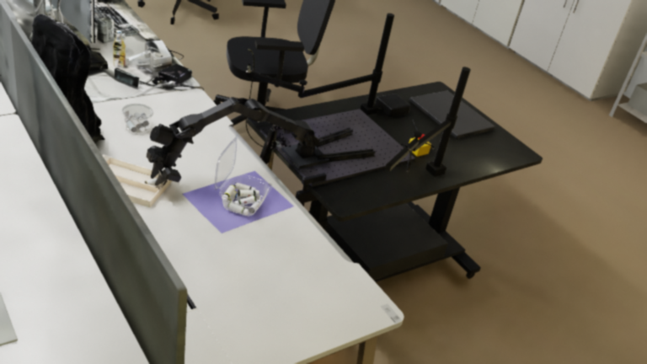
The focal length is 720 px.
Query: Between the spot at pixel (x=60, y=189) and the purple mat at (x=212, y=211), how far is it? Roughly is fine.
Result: 0.5 meters
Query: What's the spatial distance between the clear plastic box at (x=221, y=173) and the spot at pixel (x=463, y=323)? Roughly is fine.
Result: 1.5 meters
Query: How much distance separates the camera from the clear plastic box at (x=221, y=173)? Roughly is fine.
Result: 2.6 meters
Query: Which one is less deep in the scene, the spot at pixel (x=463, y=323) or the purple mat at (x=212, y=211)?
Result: the purple mat at (x=212, y=211)
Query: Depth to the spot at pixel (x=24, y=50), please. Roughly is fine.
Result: 2.6 meters
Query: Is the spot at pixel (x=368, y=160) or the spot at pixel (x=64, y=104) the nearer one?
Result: the spot at pixel (x=64, y=104)
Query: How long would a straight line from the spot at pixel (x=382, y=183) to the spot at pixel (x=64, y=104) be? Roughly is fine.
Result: 1.2 meters
